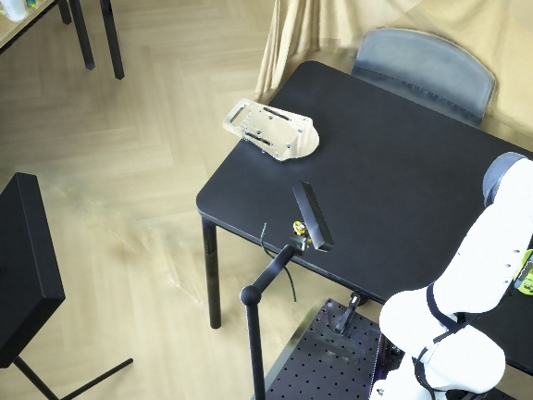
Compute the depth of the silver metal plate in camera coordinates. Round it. About 2.1 metres.
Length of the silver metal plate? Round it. About 0.3 metres.
